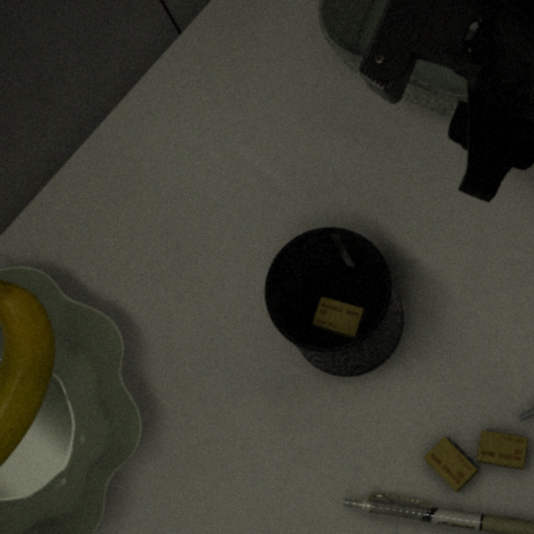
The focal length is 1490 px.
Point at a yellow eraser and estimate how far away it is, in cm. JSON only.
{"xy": [462, 468], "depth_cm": 101.7}
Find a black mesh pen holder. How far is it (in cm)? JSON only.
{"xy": [344, 284], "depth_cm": 106.8}
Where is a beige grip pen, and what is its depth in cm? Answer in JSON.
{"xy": [463, 520], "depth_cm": 100.9}
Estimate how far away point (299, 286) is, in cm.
105.3
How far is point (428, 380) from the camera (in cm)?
104.8
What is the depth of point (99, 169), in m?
1.115
